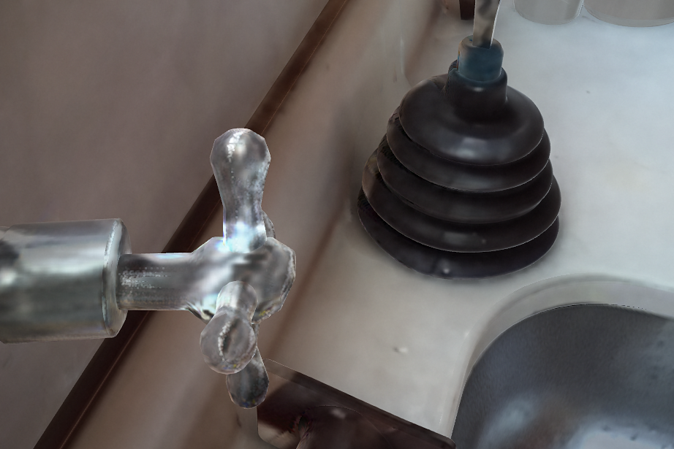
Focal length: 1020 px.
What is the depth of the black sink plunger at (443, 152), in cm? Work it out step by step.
Actual size ≈ 9.6 cm
Edge pixels: (361, 180), (543, 120)
Size in the image = √((543 - 361)² + (180 - 120)²) = 192 px
Distance from the camera = focal length · actual size / size in the image = 1020 · 9.6 / 192 = 51.0 cm
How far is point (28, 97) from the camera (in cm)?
26.8
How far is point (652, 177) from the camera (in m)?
0.579
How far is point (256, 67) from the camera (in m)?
0.454
